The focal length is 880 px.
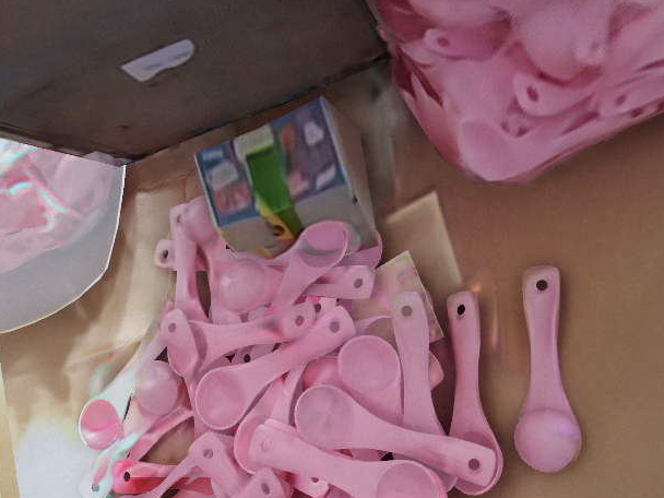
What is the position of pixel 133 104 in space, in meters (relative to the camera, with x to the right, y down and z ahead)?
(-0.113, -0.082, 0.500)

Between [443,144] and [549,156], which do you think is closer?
[549,156]

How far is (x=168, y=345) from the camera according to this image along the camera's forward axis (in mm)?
581

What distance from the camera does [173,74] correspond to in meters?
0.480

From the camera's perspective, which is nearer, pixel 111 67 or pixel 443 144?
pixel 111 67

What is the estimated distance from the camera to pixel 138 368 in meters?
0.606

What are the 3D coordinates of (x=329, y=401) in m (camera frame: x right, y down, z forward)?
(-0.002, 0.088, 0.513)

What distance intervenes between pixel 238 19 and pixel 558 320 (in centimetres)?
24.3

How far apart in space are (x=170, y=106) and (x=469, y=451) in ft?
0.847

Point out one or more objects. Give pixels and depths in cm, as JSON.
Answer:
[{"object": "small printed carton", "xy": [321, 176], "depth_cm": 51.8}, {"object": "loose pink spoon", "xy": [245, 280], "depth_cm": 56.3}]

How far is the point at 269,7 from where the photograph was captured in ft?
1.451

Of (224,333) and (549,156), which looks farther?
(224,333)

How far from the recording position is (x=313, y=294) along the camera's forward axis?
21.25 inches

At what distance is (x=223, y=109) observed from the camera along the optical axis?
0.533m

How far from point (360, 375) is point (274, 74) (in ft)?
0.593

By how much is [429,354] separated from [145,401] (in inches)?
8.00

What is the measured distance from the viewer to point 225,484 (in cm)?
53.5

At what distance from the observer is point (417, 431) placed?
19.34 inches
